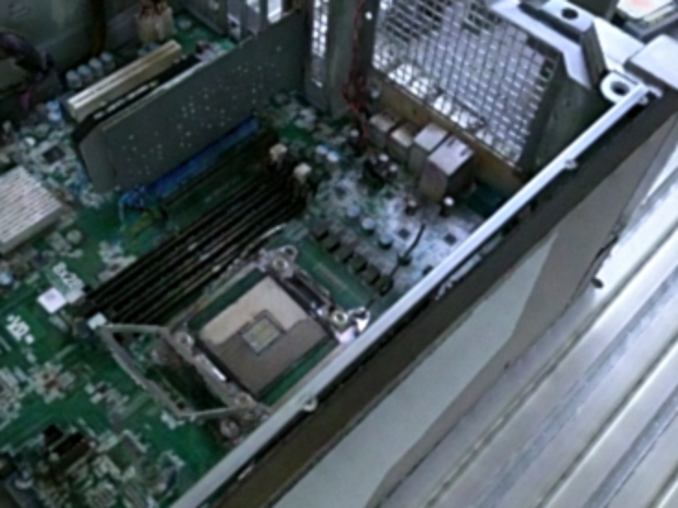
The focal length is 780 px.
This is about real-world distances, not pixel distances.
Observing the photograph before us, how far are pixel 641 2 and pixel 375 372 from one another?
18.58 inches

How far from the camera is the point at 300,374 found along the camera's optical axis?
15.93 inches

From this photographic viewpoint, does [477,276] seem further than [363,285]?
No

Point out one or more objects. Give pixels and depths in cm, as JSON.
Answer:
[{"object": "gpu", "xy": [170, 113], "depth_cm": 42.9}]

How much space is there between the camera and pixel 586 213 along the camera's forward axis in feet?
1.02

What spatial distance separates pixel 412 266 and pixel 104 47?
25.8 centimetres

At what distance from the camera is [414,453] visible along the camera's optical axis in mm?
376

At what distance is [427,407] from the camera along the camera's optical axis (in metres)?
0.32

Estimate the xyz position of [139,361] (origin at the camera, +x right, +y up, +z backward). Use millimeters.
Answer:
(-105, -56, -402)

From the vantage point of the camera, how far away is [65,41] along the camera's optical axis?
504 millimetres

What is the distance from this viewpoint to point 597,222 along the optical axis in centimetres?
34.5

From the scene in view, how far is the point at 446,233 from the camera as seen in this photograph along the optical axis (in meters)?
0.46

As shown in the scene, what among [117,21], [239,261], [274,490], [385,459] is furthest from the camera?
[117,21]

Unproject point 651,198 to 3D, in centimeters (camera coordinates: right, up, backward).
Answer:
(20.8, 3.7, -53.3)

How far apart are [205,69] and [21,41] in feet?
0.36

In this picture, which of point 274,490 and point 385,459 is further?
point 385,459

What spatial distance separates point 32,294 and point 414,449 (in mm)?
222

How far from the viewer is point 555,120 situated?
1.280 ft
